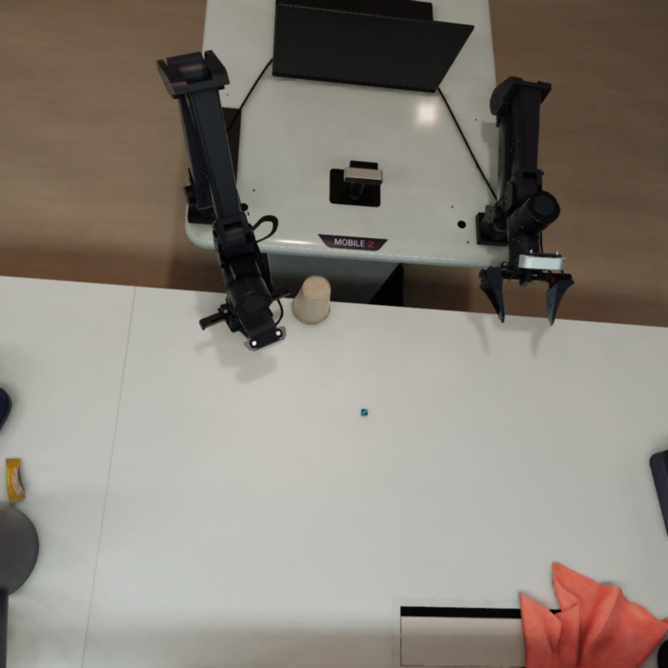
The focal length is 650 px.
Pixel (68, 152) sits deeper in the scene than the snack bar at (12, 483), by 107.4 cm.
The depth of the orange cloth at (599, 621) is 112.7 cm.
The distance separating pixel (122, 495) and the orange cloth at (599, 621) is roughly 85.8 cm.
